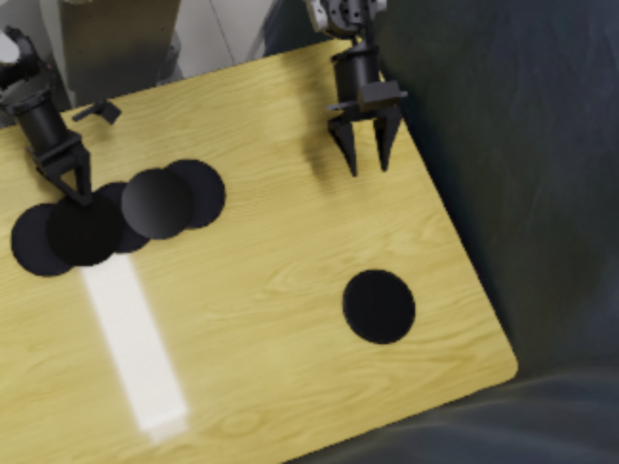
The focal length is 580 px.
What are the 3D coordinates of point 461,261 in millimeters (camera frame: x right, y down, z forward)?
(227, 46, 1017)

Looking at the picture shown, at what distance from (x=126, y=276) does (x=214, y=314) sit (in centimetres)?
14.3

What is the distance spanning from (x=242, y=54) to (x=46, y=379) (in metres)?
1.304

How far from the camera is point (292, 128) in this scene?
0.971 m

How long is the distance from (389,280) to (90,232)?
465mm

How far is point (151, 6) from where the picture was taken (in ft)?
2.616

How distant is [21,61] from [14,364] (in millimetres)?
419

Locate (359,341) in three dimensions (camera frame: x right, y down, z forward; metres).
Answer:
(0.069, 0.165, 0.930)

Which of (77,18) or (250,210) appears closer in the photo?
(77,18)

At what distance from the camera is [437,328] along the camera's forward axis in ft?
3.208

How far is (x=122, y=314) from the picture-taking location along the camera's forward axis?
814 mm

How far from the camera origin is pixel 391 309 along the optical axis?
955 mm

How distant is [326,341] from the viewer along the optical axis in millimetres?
913

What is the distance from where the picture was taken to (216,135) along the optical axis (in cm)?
92.4

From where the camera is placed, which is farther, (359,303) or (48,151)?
(359,303)

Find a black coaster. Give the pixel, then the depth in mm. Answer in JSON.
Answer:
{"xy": [159, 217], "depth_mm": 854}

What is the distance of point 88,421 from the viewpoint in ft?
2.517

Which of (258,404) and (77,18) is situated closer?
(77,18)
